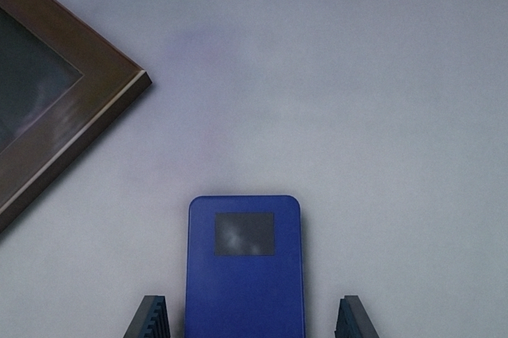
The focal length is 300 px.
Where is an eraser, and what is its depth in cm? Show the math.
Pixel: (262, 308)
Endpoints: (185, 300), (304, 300)
Size in pixels = 304 - 185 = 119 px
Real size ~ 5.4 cm
Depth = focal length * real size / size in pixels = 300 * 5.4 / 119 = 13.6 cm
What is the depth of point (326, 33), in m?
0.192
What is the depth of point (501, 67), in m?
0.187
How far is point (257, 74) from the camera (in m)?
0.186
